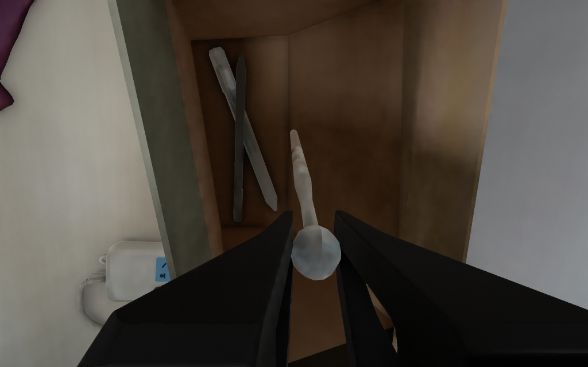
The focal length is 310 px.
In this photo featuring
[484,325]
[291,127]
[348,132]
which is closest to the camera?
[484,325]

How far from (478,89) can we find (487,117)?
0.43 inches

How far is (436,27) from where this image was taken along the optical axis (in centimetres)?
12.1

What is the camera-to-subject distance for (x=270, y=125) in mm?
374

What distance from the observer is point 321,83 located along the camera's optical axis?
26.4 cm

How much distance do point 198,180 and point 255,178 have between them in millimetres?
240

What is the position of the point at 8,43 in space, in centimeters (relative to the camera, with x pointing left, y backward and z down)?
(26.5, -28.5, -13.0)

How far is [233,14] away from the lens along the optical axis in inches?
7.82

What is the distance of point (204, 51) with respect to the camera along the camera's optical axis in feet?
1.09

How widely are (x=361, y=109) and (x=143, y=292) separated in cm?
33.2

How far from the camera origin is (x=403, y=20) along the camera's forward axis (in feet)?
0.48

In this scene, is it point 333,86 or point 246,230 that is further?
point 246,230

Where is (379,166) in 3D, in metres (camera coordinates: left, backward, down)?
(-0.054, -0.195, -0.011)

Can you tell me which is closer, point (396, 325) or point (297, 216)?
point (396, 325)

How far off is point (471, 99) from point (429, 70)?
0.02m

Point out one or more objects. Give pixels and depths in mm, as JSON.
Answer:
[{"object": "dark grey pen", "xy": [240, 89], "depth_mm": 326}, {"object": "off-white power cord", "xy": [92, 321], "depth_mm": 388}, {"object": "long white spoon", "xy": [321, 247], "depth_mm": 92}]

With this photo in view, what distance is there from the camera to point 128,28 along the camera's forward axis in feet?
0.27

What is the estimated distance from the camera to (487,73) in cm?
11.0
